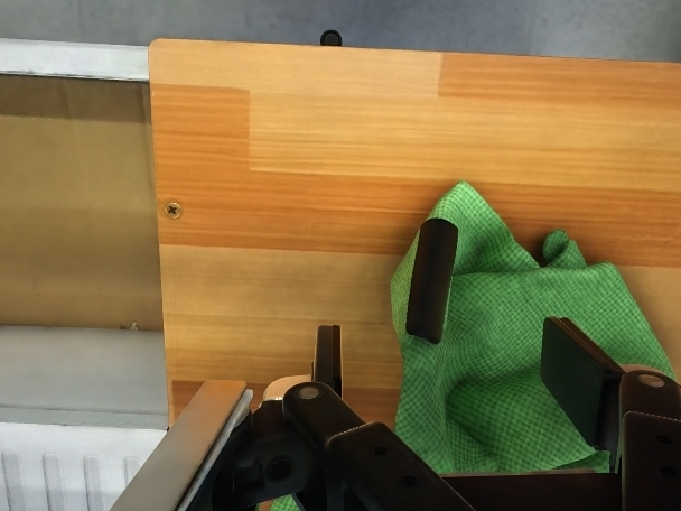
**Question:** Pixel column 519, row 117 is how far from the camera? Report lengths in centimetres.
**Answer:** Approx. 19.5 cm

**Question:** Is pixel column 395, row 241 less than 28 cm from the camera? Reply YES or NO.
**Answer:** YES

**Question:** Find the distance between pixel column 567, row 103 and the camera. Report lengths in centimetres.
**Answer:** Approx. 19.4 cm

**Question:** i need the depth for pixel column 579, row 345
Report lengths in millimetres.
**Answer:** Approx. 139 mm

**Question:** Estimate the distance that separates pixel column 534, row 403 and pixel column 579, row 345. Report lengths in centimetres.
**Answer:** Approx. 5.1 cm

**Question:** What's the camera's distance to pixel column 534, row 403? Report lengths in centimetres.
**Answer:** Approx. 18.2 cm

